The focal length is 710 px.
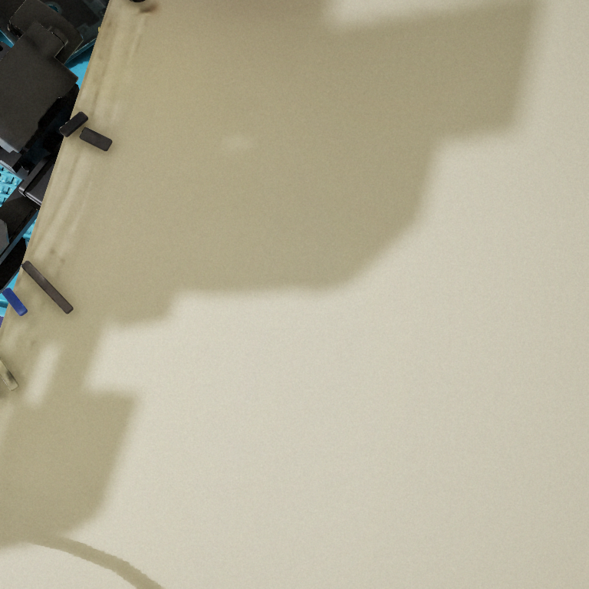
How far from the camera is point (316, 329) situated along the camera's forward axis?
1.019 feet

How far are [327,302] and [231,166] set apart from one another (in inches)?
2.98

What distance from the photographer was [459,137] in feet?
1.117

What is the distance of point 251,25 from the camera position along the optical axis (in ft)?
1.106

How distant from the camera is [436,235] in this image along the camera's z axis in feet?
1.077

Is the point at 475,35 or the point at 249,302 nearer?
the point at 249,302

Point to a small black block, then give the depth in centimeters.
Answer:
(77, 119), 31.3 centimeters

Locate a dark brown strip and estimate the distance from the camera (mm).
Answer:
(34, 271), 296 mm

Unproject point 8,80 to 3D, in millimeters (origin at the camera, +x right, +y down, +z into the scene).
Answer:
(-133, -100, 331)

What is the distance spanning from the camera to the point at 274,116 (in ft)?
1.079

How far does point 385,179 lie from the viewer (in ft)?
1.084

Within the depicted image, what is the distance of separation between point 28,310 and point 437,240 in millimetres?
183

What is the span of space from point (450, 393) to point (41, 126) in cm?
25.7

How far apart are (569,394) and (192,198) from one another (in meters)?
0.192

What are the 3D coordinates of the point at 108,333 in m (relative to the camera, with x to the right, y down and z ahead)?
(-0.078, 0.017, 0.297)

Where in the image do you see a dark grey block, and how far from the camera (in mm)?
(98, 143), 312 mm

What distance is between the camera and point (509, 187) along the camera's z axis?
0.339 m

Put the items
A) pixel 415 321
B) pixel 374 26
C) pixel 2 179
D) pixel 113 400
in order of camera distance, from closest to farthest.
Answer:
pixel 113 400 < pixel 415 321 < pixel 374 26 < pixel 2 179

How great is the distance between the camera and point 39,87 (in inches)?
13.25

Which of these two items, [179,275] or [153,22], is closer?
[179,275]
